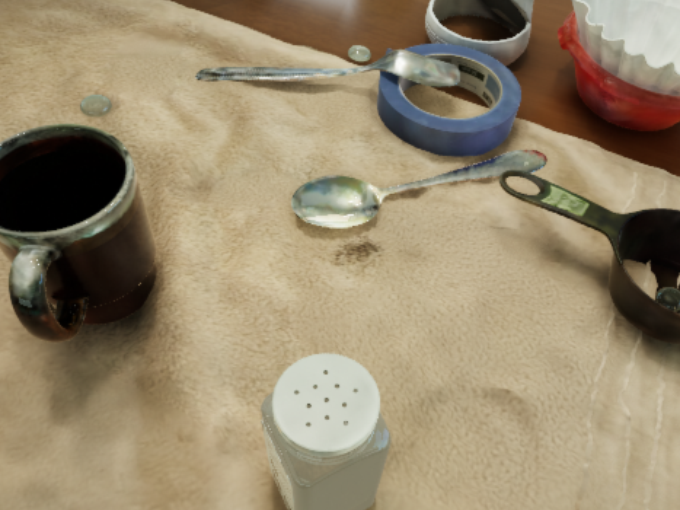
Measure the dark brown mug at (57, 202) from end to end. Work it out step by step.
Physical size ≈ 10.6 cm
Edges: (29, 128), (105, 323)
Size in pixels = √((105 − 29)² + (323 − 128)²) = 209 px
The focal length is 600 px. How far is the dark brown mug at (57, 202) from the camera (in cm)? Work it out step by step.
Distance from the camera = focal length × physical size ÷ size in pixels = 600 × 10.6 ÷ 209 = 30.4 cm
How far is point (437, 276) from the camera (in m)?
0.381
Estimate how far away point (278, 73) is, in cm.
46.0
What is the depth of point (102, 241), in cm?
28.1
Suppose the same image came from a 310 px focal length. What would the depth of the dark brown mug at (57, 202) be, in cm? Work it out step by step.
Distance from the camera = focal length × physical size ÷ size in pixels = 310 × 10.6 ÷ 209 = 15.7 cm
